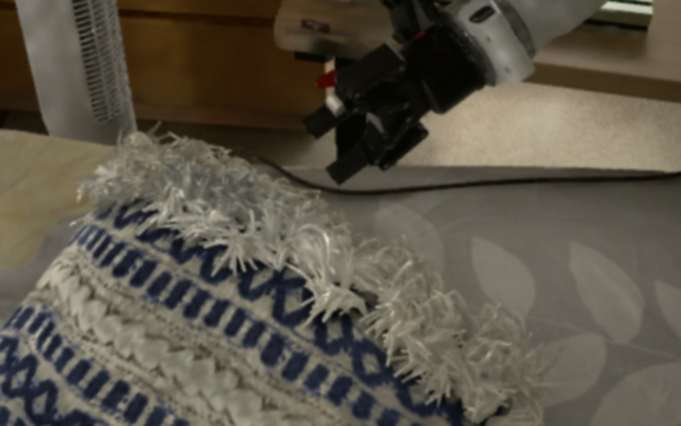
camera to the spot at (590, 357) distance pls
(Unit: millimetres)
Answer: approx. 1079 mm
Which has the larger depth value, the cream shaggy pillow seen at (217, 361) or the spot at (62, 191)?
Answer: the spot at (62, 191)
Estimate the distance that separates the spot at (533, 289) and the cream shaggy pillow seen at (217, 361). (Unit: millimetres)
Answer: approx. 394 mm
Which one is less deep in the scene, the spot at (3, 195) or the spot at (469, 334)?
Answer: the spot at (469, 334)
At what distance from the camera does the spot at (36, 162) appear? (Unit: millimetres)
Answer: approx. 1236 mm
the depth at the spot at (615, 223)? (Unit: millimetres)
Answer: approx. 1203 mm
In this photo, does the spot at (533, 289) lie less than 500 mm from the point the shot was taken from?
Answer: no
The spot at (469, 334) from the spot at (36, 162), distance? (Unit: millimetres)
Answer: approx. 563 mm
